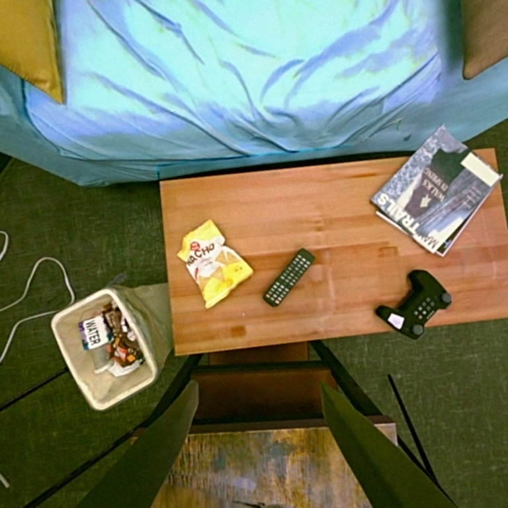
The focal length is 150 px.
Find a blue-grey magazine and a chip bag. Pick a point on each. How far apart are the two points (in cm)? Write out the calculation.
Blue-grey magazine: pixel (443, 200), depth ≈ 39.4 cm
Chip bag: pixel (219, 278), depth ≈ 37.2 cm
Gap in the image plane ≈ 60.6 cm
Depth gap = 39.4 − 37.2 = 2.2 cm
Straight-line distance = √(gap in the image plane² + depth gap²) = √(60.6² + 2.2²) = 60.6 cm
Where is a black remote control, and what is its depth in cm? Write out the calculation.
Location: (290, 272)
Edges: (268, 303), (309, 252)
Size in pixels = √((309 − 268)² + (303 − 252)²) = 65 px
Actual size ≈ 16.3 cm
Depth = focal length × actual size ÷ size in pixels = 150 × 16.3 ÷ 65 = 37.6 cm
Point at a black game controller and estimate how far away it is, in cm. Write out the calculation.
Location: (405, 321)
Edges: (393, 329), (437, 281)
Size in pixels = √((437 − 393)² + (329 − 281)²) = 65 px
Actual size ≈ 15.4 cm
Depth = focal length × actual size ÷ size in pixels = 150 × 15.4 ÷ 65 = 35.5 cm
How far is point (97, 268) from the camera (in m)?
0.852
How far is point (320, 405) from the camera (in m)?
0.456
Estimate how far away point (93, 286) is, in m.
0.848
